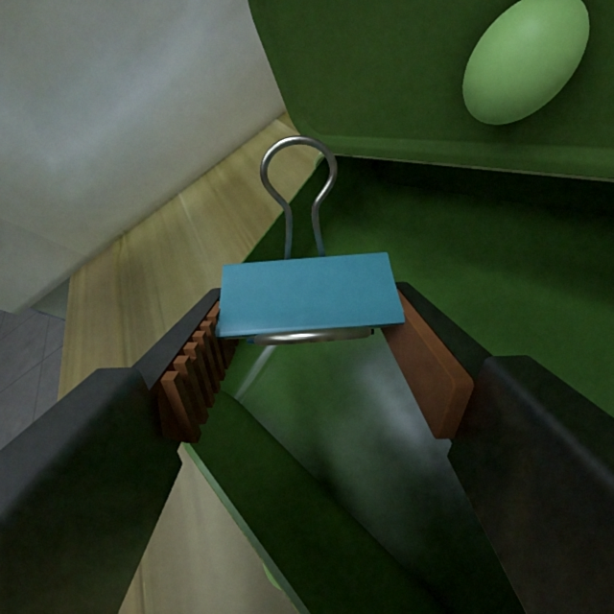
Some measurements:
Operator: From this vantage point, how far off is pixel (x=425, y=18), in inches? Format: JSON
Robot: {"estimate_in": 2.7}
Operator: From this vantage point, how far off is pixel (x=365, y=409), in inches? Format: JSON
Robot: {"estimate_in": 5.2}
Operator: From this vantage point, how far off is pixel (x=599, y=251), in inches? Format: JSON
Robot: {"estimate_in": 4.9}
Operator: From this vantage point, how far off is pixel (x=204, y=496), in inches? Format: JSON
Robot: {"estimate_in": 6.0}
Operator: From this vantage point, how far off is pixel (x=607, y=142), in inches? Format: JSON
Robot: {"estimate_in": 2.7}
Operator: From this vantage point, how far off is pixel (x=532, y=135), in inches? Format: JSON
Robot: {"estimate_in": 3.0}
